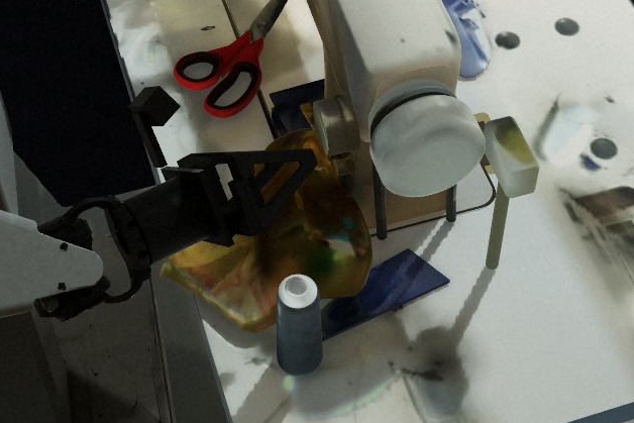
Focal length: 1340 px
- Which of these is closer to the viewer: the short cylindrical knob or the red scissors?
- the short cylindrical knob
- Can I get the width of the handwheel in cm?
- ~9.0 centimetres
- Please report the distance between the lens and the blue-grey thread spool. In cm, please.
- ~113.5 centimetres
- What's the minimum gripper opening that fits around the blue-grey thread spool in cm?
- ~3.7 centimetres
